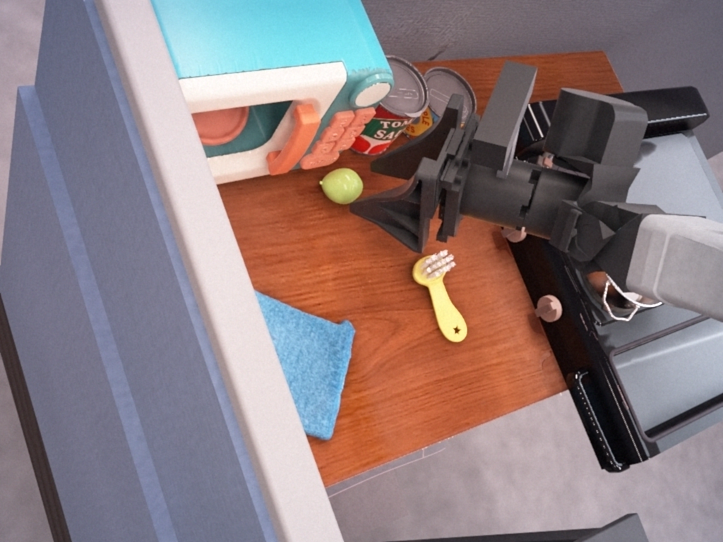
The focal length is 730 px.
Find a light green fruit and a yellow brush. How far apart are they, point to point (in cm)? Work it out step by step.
Light green fruit: at (343, 185), depth ≈ 68.4 cm
Yellow brush: at (426, 267), depth ≈ 71.9 cm
Offset across the image ≈ 11.2 cm
Depth offset = 71.9 − 68.4 = 3.5 cm
Straight-line distance = √(offset across the image² + depth offset²) = √(11.2² + 3.5²) = 11.7 cm
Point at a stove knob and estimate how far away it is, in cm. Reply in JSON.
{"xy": [552, 311], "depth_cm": 74.4}
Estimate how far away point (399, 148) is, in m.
0.666
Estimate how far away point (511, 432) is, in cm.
163.7
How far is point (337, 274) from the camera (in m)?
0.684
